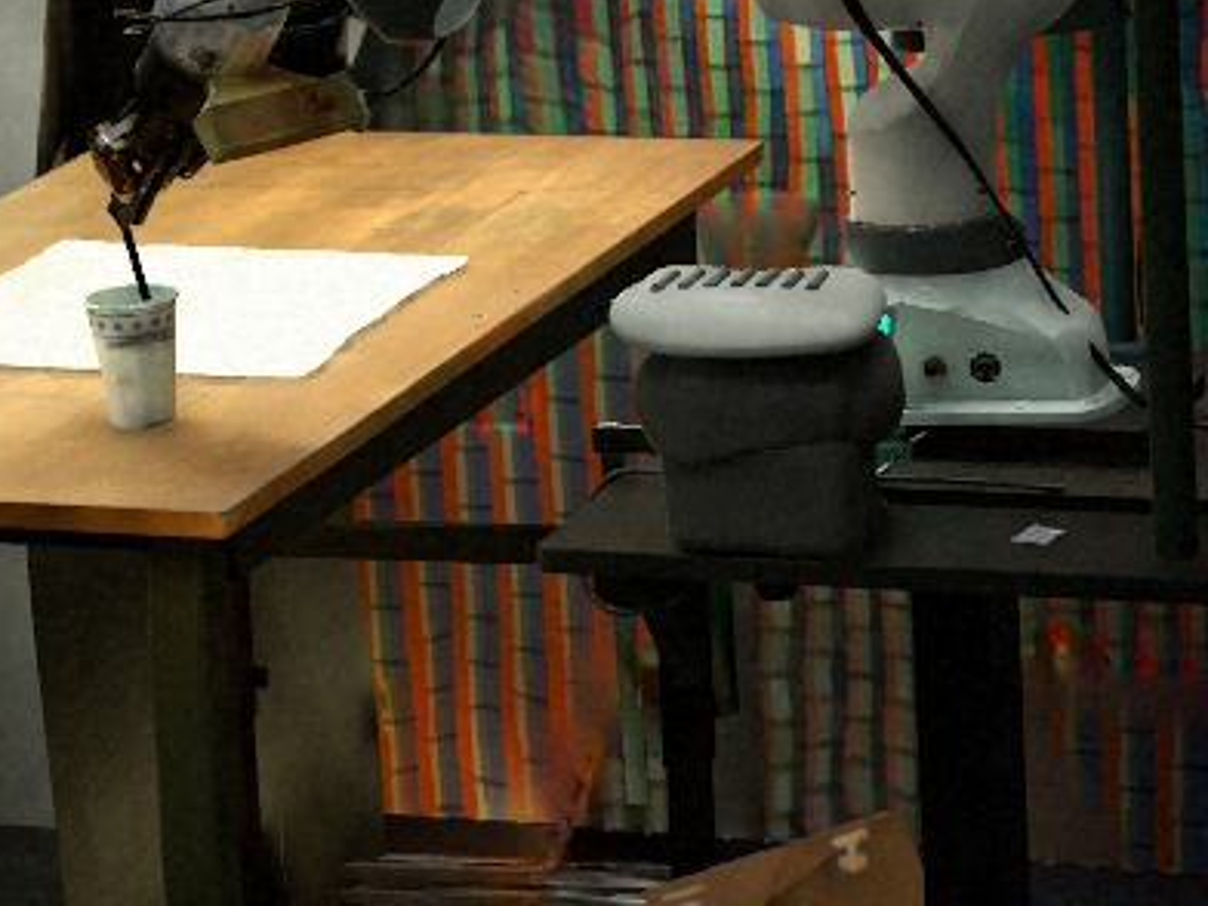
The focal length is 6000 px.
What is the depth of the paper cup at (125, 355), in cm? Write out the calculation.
Real size ≈ 5.8 cm
Opposite edges: (96, 355), (175, 355)
Apparent size = 175 - 96 = 79 px
Distance from the camera = focal length · real size / apparent size = 6000 · 5.8 / 79 = 440.5 cm
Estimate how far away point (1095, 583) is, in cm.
415.3
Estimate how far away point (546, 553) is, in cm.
430.3
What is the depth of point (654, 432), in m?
4.237
